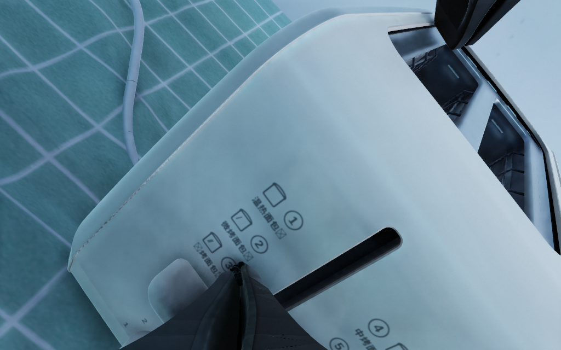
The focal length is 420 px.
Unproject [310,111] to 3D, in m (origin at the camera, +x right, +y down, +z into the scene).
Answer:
(0.007, -0.015, 0.102)

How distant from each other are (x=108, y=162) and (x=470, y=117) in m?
0.184

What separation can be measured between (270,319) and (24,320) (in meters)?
0.139

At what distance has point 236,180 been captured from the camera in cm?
11.4

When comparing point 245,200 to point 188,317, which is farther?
point 245,200

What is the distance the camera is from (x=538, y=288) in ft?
0.338

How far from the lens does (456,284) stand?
9.9 centimetres

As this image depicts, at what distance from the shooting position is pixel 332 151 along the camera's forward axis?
10.1 centimetres

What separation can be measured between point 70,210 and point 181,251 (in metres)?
0.108

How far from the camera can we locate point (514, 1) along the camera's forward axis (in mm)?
176

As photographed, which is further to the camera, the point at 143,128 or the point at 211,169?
the point at 143,128

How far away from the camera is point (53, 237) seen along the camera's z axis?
7.19 inches

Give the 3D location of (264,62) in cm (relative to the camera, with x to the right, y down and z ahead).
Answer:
(-0.4, -2.8, 10.2)

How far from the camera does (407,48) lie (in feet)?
0.517

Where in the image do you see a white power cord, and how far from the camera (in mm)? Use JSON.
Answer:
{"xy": [132, 65], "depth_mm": 264}

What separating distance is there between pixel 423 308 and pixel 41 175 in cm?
18.9

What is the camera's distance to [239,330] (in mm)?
117

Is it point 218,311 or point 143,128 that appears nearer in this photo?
point 218,311
